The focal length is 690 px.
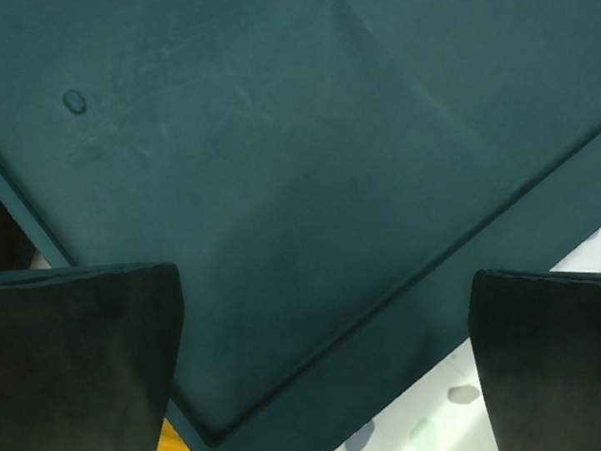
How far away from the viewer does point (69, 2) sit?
14.0cm

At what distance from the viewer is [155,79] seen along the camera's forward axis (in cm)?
13.9

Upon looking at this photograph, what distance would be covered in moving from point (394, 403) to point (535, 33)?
187 millimetres

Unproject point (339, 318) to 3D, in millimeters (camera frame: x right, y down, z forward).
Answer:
(8, 18, 134)

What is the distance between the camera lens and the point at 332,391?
5.05 inches

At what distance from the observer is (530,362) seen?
0.084 meters

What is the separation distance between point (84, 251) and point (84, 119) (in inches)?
1.04

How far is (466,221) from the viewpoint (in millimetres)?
137

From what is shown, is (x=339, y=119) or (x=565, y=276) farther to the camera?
(x=339, y=119)

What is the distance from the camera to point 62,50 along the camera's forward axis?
0.139 meters

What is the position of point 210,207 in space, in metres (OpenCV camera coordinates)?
(-0.018, -0.004, 0.136)

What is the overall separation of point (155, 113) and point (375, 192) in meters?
0.047

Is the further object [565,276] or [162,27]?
[162,27]

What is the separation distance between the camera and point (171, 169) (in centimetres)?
13.7

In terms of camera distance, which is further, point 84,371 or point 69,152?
point 69,152

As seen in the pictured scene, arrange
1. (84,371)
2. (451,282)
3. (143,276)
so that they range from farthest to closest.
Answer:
(451,282)
(143,276)
(84,371)

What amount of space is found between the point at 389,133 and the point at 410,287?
0.103 feet

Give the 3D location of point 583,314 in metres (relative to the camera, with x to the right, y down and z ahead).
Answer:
(0.028, 0.009, 0.068)

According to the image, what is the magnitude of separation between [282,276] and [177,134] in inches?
1.39

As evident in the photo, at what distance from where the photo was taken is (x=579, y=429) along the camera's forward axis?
7.0cm

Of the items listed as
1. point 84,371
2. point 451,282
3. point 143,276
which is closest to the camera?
point 84,371

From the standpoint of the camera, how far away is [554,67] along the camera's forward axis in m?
0.142

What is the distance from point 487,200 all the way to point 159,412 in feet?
0.251
